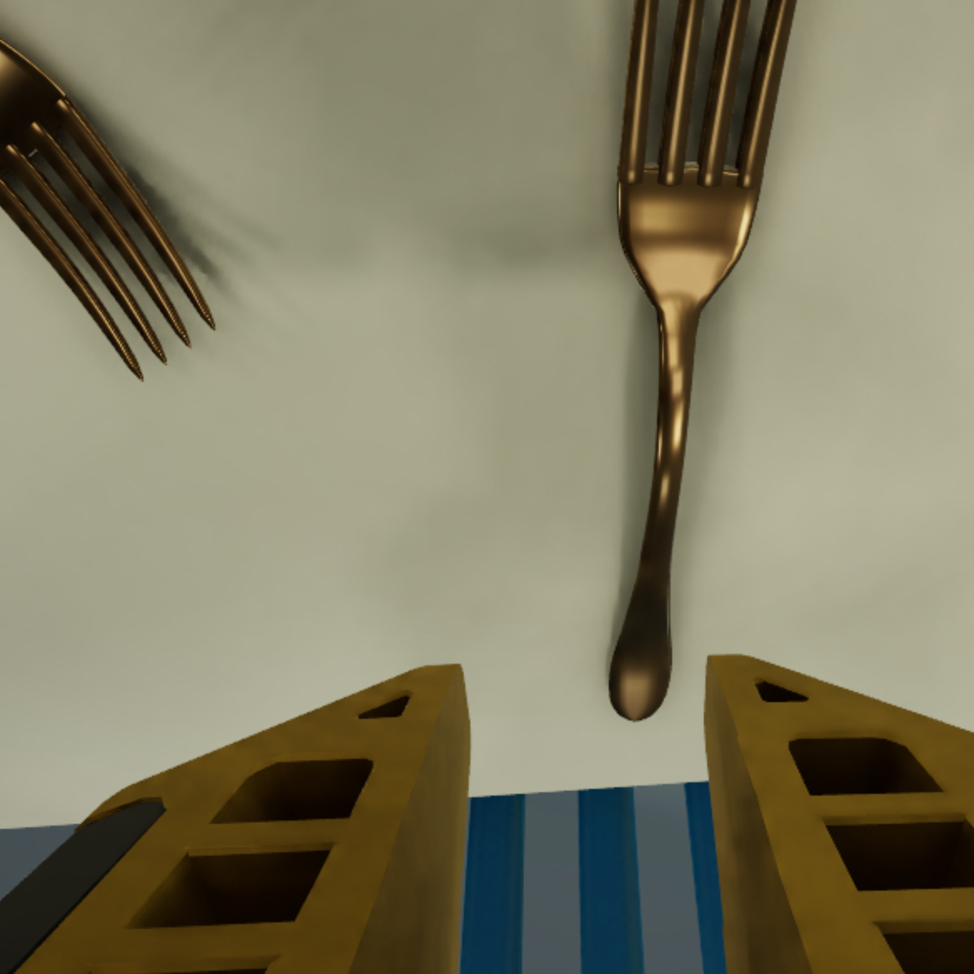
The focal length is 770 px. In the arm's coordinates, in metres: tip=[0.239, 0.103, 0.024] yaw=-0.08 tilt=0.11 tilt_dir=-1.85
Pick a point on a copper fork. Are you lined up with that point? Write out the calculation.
Copper fork: at (10, 100)
Going straight down, the gripper lands at: (591, 347)
Error right in the picture ≈ -0.100 m
Error up in the picture ≈ 0.051 m
Picture right, in the arm's axes = (cos(yaw), sin(yaw)) = (cos(-0.08), sin(-0.08)) = (0.997, -0.080)
Picture up, in the arm's axes = (-sin(yaw), cos(yaw)) = (0.080, 0.997)
Move = error right × picture right + error up × picture up = -0.100 × (0.997, -0.080) + 0.051 × (0.080, 0.997) = (-0.096, 0.059) m
New position = tip + move = (0.239, 0.103) + (-0.096, 0.059) = (0.143, 0.162) m
Distance to move = √((-0.096)² + 0.059²) = 0.113 m
Lined up (within 0.02 m)? 0.113 ≥ 0.02, so no
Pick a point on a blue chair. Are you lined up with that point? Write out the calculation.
Blue chair: at (609, 946)
Going straight down, the gripper lands at: (591, 347)
Error right in the picture ≈ 0.003 m
Error up in the picture ≈ -0.353 m
Picture right, in the arm's axes = (cos(yaw), sin(yaw)) = (cos(-0.08), sin(-0.08)) = (0.997, -0.080)
Picture up, in the arm's axes = (-sin(yaw), cos(yaw)) = (0.080, 0.997)
Move = error right × picture right + error up × picture up = 0.003 × (0.997, -0.080) + (-0.353) × (0.080, 0.997) = (-0.025, -0.352) m
New position = tip + move = (0.239, 0.103) + (-0.025, -0.352) = (0.214, -0.249) m
Distance to move = √((-0.025)² + (-0.352)²) = 0.353 m
Lined up (within 0.02 m)? 0.353 ≥ 0.02, so no
